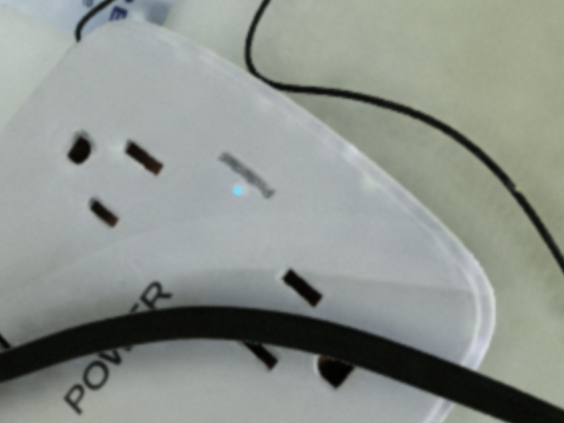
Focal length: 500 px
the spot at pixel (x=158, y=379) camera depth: 8.4 cm
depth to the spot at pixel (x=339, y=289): 8.1 cm
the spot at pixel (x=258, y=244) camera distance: 8.5 cm
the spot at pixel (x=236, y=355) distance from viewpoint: 8.2 cm
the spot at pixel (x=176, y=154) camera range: 9.2 cm
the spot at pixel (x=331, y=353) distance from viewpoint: 7.6 cm
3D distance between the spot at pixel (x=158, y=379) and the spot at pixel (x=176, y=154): 4.0 cm
